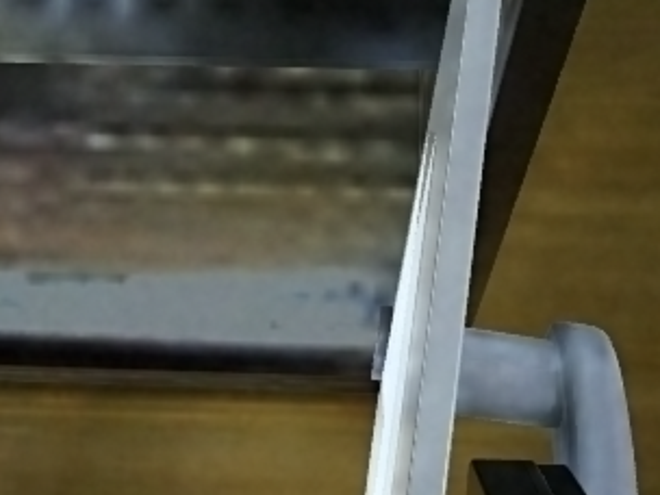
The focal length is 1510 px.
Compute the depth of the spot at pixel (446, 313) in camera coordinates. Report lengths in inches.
The spot at pixel (446, 313) sits about 8.9 in away.
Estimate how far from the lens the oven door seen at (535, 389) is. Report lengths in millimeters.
238 mm.
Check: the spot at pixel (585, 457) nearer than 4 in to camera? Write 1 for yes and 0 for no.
0
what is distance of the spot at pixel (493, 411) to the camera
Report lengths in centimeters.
It's about 24.0 cm away.
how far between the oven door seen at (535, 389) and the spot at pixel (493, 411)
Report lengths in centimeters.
About 0.7 cm apart.
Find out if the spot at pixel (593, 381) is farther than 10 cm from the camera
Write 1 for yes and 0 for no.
1
